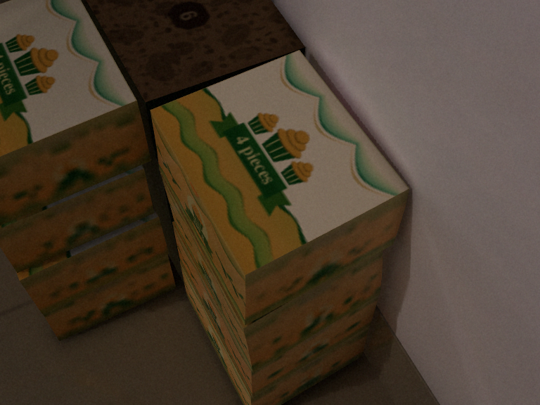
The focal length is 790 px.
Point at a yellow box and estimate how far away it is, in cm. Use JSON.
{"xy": [73, 283], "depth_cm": 66.9}
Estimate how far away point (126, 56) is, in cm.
56.6
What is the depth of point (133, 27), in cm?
58.2
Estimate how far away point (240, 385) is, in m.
0.67
